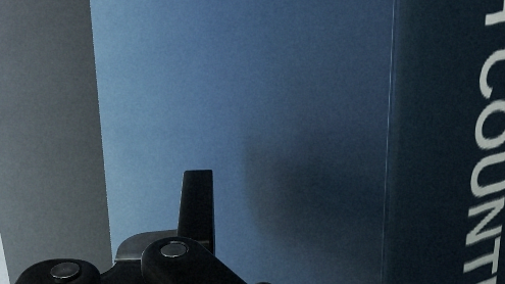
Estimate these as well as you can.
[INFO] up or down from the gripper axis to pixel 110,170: down
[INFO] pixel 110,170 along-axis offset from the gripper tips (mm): 128
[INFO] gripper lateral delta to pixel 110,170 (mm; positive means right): -84
